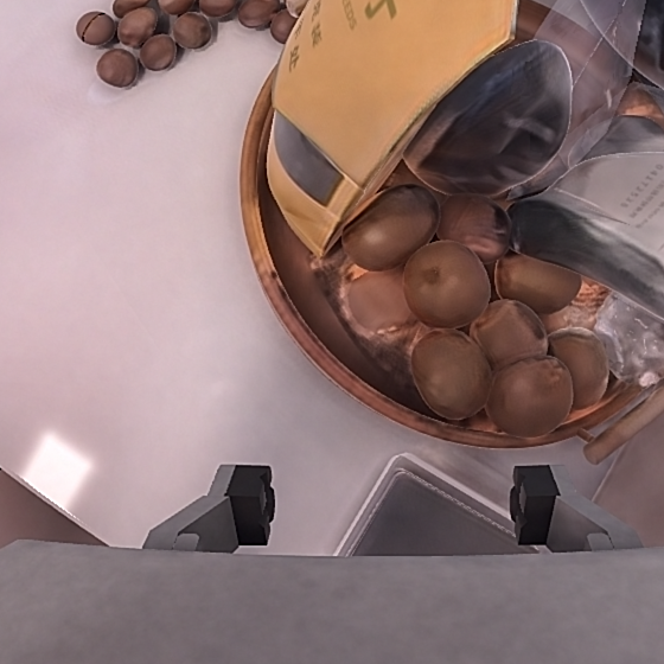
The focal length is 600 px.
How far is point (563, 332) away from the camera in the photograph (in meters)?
0.313

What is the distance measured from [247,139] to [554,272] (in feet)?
0.569

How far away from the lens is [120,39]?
1.057ft

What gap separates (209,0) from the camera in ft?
1.060

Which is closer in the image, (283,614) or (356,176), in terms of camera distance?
(283,614)

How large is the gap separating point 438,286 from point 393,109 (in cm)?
12.3

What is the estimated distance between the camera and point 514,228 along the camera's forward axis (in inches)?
12.23

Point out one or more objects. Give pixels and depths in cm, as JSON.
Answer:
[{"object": "brown oval food", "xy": [454, 286], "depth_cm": 28.3}]

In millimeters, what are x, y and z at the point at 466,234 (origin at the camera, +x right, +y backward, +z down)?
(69, -305, -52)

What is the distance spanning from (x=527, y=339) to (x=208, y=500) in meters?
0.200

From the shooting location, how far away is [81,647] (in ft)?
0.317

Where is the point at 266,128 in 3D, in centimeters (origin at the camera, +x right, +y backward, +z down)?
(-3.8, -33.0, -11.6)

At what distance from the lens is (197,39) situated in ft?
1.072

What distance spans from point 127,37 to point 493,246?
0.245 metres

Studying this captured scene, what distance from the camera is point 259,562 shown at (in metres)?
0.118

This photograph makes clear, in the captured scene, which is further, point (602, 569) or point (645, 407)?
point (645, 407)

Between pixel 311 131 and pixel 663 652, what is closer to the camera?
pixel 663 652

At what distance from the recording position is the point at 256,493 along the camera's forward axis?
0.155 meters
